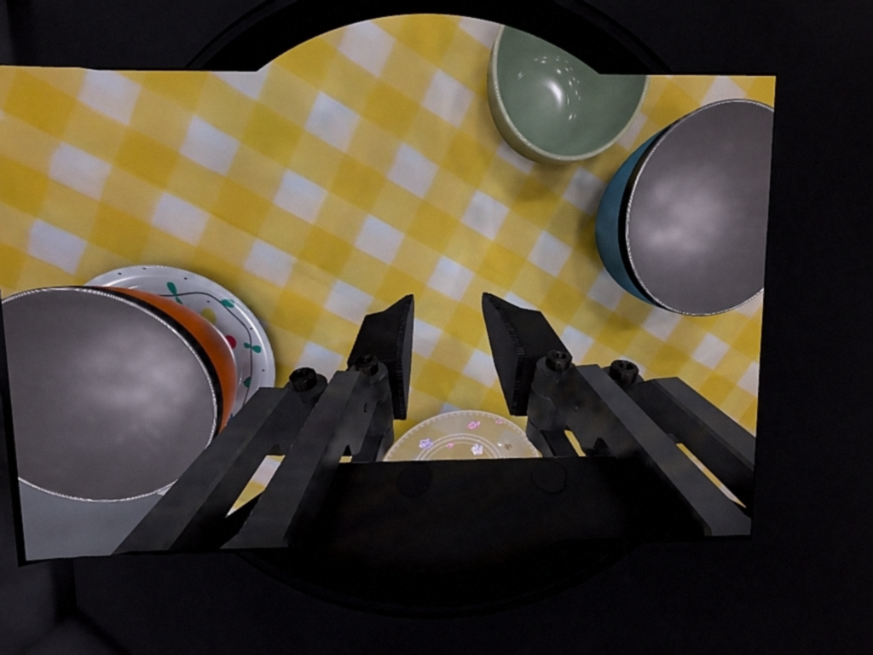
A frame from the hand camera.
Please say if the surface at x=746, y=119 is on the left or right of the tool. right
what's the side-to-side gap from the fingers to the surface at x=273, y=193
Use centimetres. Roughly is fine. left: 12 cm
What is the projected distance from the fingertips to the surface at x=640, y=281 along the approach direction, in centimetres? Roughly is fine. roughly 5 cm
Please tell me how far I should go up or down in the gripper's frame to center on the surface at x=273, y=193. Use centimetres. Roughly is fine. up: 3 cm
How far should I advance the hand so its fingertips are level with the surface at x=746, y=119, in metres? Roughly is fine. roughly 0.10 m
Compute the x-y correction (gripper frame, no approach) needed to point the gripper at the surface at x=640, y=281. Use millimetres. right: 119 mm, down: 12 mm
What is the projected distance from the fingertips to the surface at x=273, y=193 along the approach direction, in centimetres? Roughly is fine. roughly 11 cm
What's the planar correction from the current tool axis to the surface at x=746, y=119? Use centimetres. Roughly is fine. right: 18 cm, up: 7 cm
